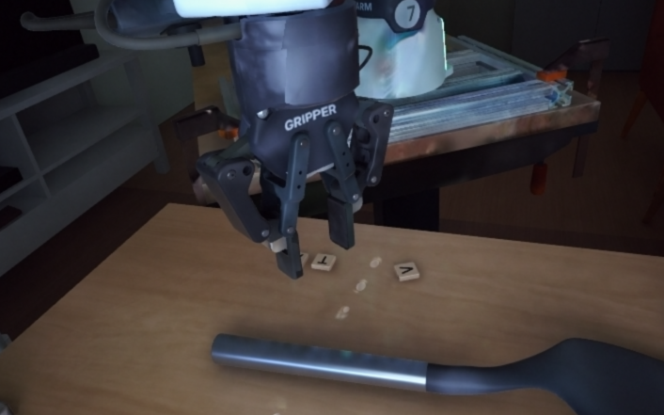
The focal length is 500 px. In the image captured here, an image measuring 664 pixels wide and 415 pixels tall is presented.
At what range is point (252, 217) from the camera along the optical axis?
0.29m

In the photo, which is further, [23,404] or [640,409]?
[23,404]

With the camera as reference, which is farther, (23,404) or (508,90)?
(508,90)

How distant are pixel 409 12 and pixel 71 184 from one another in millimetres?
1622

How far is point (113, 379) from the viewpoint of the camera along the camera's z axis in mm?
375

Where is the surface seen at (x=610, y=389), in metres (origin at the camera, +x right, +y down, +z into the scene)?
(0.163, 0.106, 0.294)

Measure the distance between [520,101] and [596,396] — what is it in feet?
1.77

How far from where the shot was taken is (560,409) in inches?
12.56

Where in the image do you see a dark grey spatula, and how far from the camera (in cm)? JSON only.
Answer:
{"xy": [662, 403], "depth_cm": 29.7}

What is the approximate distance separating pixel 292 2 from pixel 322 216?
125.9 centimetres

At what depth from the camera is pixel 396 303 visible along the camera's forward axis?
1.362ft

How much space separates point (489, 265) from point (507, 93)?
37.9 cm

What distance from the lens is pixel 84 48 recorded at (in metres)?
1.94

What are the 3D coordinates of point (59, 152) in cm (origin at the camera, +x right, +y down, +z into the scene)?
(-101.1, -20.3, 186.5)

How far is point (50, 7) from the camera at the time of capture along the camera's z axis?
73.86 inches

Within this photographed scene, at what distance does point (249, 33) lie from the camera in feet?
0.83

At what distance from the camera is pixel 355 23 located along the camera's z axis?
273mm

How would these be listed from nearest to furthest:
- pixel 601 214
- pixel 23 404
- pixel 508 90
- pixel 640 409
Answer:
pixel 640 409 < pixel 23 404 < pixel 508 90 < pixel 601 214
